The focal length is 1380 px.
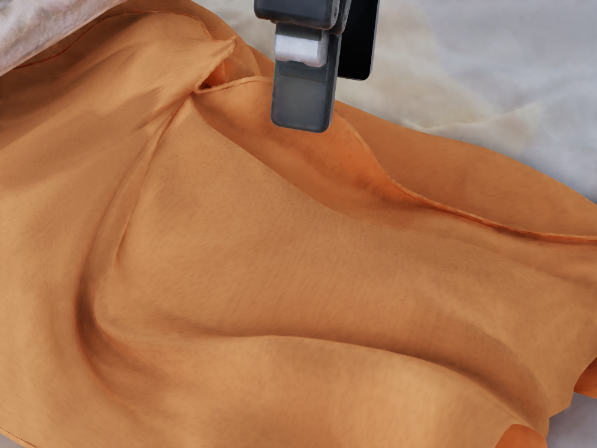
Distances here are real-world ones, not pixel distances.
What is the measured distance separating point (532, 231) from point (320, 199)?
9.9cm

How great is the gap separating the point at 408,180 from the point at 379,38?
0.388ft

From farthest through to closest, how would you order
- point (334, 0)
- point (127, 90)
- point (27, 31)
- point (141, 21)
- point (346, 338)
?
point (141, 21) > point (27, 31) > point (127, 90) > point (346, 338) > point (334, 0)

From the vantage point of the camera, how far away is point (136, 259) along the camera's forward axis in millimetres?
511

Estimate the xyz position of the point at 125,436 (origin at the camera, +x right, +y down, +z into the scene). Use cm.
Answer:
(-5.9, 7.2, 46.7)

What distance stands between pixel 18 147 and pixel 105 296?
10.0 centimetres

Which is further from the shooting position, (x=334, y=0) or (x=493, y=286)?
(x=493, y=286)

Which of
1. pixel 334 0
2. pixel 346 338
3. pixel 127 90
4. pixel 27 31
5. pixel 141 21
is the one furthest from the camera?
pixel 141 21

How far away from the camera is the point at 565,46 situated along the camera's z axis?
2.396 ft

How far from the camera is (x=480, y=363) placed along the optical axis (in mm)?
470

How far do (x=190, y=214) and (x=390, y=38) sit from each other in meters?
0.25

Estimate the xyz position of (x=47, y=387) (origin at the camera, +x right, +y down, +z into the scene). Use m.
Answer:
(-0.087, 0.057, 0.478)

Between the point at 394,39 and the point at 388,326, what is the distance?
0.28m

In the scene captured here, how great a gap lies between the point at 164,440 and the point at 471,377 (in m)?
0.11

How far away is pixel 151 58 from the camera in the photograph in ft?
1.89

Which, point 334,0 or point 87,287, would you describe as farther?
point 87,287

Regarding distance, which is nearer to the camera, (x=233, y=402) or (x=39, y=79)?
(x=233, y=402)

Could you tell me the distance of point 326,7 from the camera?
0.45 m

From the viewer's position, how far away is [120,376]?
1.612 ft

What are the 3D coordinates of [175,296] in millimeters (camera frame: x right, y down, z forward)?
(-45, 26, 505)

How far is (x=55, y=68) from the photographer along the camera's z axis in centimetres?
68.0

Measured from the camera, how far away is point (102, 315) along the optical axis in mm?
493

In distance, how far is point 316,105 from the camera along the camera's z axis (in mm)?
496
